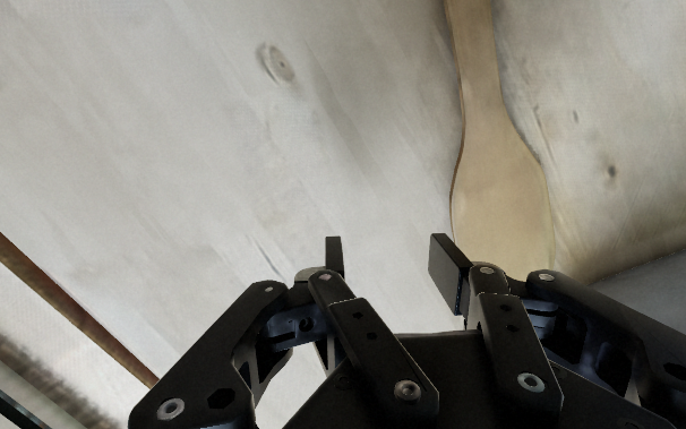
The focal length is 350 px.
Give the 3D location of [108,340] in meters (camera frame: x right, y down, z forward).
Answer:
(-0.157, 0.084, 0.237)

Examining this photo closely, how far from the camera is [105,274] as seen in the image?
8.44 inches

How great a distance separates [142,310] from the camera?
22.4 cm

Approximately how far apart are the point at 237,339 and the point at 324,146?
0.419 feet

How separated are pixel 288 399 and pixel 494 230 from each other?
0.613 ft

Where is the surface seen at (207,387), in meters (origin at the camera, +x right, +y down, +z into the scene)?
(-0.029, 0.037, 0.076)

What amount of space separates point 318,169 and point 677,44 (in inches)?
8.22

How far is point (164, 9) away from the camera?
6.72 inches

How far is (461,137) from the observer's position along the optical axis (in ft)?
0.655

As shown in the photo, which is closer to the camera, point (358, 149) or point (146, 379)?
point (358, 149)

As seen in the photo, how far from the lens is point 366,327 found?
0.088 meters

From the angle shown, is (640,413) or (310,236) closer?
(640,413)

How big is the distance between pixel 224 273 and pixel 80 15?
14.9 centimetres

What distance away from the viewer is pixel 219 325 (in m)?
0.097

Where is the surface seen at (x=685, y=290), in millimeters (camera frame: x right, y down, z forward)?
(203, 45, 204)

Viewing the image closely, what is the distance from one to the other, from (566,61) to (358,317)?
7.38 inches

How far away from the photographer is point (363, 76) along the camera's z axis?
0.186m

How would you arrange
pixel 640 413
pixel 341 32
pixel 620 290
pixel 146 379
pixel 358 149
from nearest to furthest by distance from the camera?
pixel 640 413
pixel 341 32
pixel 358 149
pixel 620 290
pixel 146 379

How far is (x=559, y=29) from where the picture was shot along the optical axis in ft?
0.604

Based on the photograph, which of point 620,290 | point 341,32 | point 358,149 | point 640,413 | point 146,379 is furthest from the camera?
point 146,379

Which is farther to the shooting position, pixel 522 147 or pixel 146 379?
pixel 146 379

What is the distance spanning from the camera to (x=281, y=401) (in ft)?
0.840

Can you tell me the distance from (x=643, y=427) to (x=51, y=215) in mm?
263
